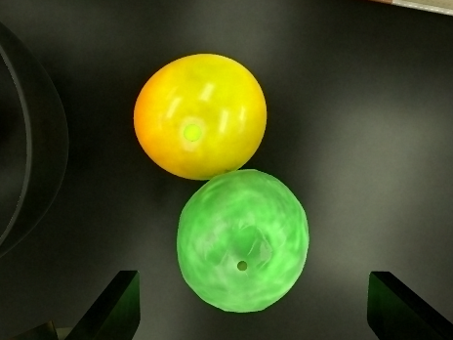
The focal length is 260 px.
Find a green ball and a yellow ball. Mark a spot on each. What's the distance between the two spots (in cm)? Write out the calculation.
Green ball: pixel (258, 215), depth ≈ 12.0 cm
Yellow ball: pixel (198, 101), depth ≈ 12.3 cm
Difference in the image plane ≈ 6.1 cm
Depth difference = 12.3 - 12.0 = 0.3 cm
Distance = sqrt(difference in the image plane^2 + depth difference^2) = sqrt(6.1^2 + 0.3^2) = 6.1 cm
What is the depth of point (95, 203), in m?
0.191
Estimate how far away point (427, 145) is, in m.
0.186
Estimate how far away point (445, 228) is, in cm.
19.2
